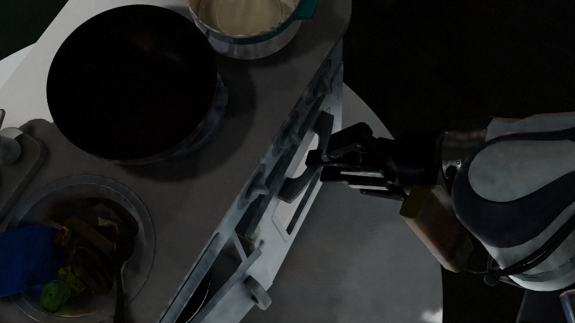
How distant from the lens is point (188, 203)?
2.593 feet

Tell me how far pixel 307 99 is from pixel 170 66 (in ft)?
0.55

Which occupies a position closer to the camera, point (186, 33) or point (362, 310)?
point (186, 33)

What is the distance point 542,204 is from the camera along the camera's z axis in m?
0.62

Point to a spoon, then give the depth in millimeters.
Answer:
(123, 254), 797 millimeters

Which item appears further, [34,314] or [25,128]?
[25,128]

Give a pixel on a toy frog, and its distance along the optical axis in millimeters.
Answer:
(53, 302), 755 millimeters

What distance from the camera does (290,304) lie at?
1195 mm

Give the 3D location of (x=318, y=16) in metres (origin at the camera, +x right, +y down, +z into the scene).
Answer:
(0.036, -0.165, 0.861)

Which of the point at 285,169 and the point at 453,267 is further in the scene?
the point at 285,169

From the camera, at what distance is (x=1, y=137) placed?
2.511 ft

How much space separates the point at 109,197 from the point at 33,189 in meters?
0.08

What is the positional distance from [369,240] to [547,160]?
0.62 meters

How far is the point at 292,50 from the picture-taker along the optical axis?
2.781 feet

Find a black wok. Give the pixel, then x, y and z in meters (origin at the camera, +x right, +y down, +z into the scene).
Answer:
(127, 82), at (-0.173, -0.085, 0.811)

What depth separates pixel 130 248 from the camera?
0.80m

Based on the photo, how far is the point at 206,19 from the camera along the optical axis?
0.83m

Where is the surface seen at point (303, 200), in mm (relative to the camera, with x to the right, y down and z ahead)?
(23, 59, 1131)

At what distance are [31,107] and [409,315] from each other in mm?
660

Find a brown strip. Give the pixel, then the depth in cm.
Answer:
(82, 229), 80.6 cm

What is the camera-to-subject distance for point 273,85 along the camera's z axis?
0.83 meters
